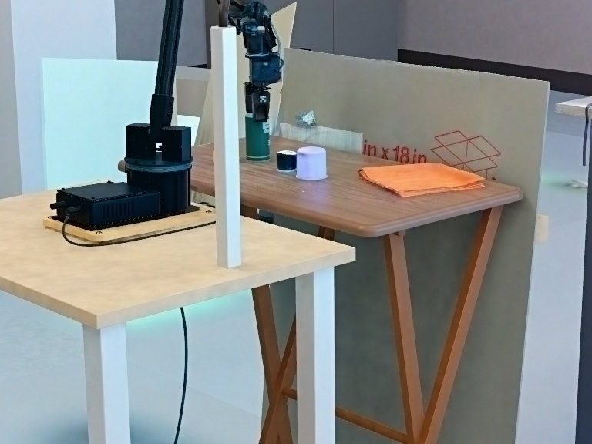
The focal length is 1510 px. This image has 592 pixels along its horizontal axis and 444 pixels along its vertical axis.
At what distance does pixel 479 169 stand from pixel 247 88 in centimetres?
42.0

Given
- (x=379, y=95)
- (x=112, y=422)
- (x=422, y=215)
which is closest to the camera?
(x=112, y=422)

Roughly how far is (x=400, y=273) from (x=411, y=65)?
416 millimetres

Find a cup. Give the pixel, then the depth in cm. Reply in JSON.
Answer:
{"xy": [311, 159], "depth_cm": 235.3}

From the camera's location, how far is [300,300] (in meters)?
2.019

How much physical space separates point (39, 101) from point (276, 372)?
2.025m

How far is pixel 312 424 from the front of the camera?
2047 mm

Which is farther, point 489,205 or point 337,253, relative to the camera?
point 489,205

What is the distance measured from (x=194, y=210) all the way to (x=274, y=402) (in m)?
0.495

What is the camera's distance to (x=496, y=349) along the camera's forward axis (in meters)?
2.374

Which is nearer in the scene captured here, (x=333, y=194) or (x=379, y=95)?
(x=333, y=194)

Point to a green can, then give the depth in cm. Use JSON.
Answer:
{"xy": [260, 154], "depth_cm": 249.3}

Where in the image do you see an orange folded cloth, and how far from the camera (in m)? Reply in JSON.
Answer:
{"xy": [431, 173], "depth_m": 2.366}

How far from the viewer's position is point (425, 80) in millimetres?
2442

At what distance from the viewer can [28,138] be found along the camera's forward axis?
4344 mm

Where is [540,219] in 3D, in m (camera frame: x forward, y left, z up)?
(2.318, -0.376, 0.004)

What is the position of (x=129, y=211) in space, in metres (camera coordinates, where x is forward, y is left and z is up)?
(2.101, 0.232, 0.015)

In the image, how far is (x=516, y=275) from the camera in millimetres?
2332

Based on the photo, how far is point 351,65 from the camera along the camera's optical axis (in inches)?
101.03

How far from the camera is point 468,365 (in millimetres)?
2421
